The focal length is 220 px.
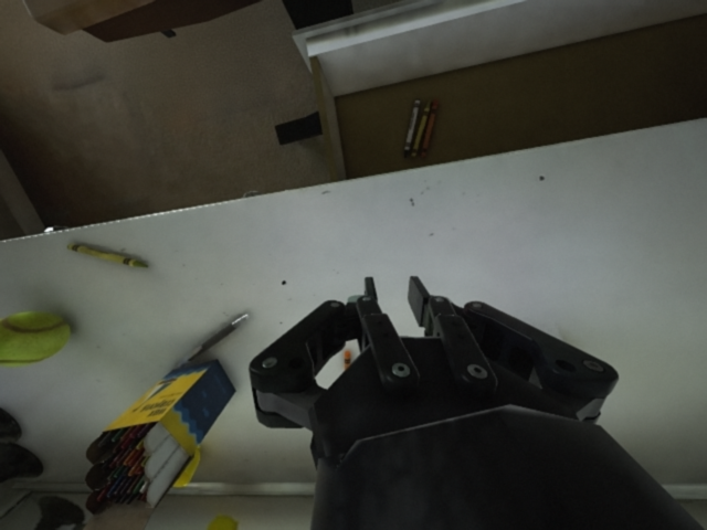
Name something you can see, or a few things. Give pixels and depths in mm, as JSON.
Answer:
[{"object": "crayon box", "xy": [178, 438], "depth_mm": 225}, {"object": "tennis ball", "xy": [40, 327], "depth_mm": 260}, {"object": "pen", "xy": [210, 345], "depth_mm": 274}]

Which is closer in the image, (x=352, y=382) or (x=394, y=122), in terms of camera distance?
(x=352, y=382)

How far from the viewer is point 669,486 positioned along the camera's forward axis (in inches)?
11.48

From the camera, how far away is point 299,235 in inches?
9.18

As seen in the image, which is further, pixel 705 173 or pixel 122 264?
pixel 122 264

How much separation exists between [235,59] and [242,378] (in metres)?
1.230

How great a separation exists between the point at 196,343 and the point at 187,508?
0.307 meters

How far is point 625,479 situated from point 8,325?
480mm

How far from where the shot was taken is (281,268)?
0.809ft

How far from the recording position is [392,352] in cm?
8.0

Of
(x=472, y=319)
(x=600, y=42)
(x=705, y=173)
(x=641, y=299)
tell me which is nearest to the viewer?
(x=472, y=319)

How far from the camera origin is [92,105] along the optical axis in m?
1.018

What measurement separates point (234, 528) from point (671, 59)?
969 millimetres

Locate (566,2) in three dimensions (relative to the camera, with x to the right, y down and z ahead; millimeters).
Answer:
(244, -302, 254)

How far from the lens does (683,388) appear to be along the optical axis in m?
0.250

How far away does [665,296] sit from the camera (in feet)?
0.724

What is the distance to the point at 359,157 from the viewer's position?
417 mm

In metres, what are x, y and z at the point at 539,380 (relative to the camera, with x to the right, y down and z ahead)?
(0.072, 0.044, 0.085)
